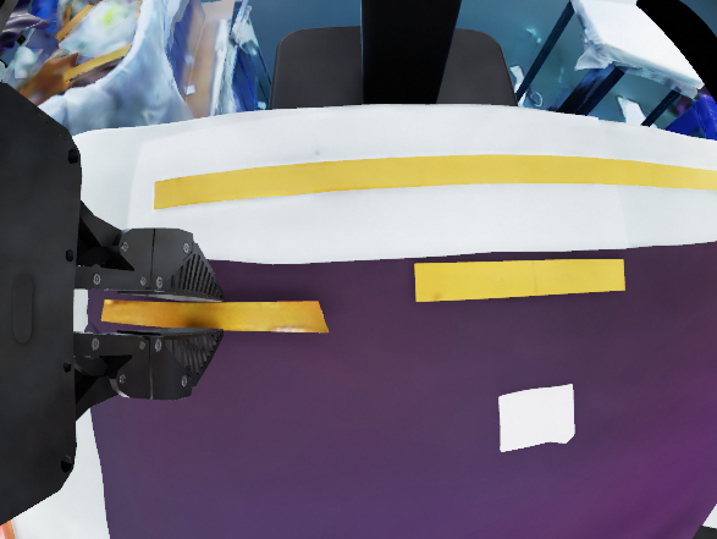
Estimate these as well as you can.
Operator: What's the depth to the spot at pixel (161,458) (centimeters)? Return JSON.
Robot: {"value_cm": 22.3}
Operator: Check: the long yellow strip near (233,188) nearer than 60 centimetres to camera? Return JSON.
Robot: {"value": true}
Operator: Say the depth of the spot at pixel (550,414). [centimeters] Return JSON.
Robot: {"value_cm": 22.4}
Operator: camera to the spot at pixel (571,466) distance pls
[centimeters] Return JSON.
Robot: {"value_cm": 21.6}
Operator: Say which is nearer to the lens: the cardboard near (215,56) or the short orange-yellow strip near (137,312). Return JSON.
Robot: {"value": "short orange-yellow strip"}
